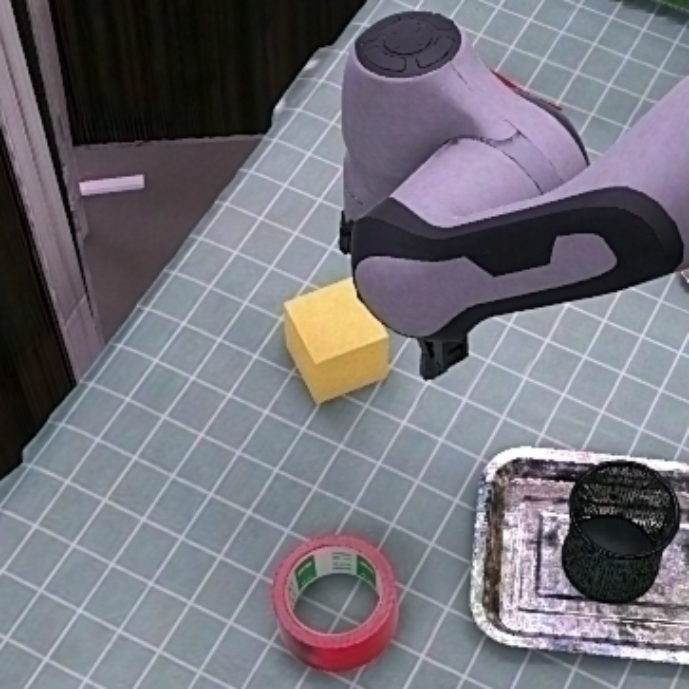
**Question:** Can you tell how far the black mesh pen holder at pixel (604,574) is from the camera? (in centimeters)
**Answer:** 123

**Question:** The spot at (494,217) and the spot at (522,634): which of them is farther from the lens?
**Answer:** spot at (522,634)

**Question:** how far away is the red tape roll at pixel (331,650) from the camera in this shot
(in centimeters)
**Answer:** 122

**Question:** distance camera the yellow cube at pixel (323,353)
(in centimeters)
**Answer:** 134

